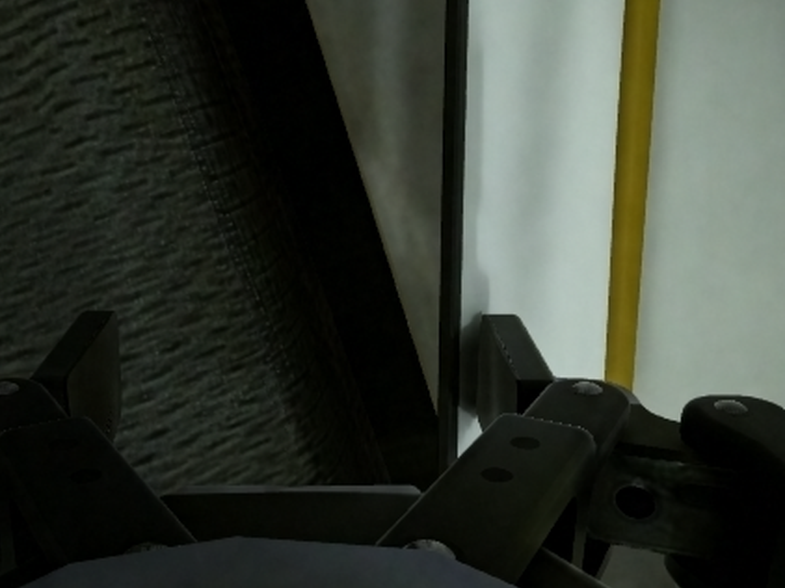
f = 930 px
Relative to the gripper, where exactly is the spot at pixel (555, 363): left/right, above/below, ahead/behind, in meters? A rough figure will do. Roughly 0.07 meters right, 0.02 meters down and 0.05 meters forward.
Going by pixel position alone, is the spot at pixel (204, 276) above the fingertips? Yes.
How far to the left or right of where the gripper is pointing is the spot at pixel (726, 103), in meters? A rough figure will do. Roughly 0.13 meters right for the spot at pixel (726, 103).
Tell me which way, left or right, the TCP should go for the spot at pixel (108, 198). Left, that's it.
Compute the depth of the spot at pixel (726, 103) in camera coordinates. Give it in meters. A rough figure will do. Depth: 0.29 meters.
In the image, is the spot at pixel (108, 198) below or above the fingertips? In the image, the spot at pixel (108, 198) is above the fingertips.
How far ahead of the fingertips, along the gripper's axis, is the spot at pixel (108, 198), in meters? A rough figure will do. Still 0.29 meters.
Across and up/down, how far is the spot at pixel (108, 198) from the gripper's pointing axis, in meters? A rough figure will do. In the gripper frame, pointing the fingers straight at the spot at pixel (108, 198) calls for a shift of 0.10 meters left and 0.03 meters down.
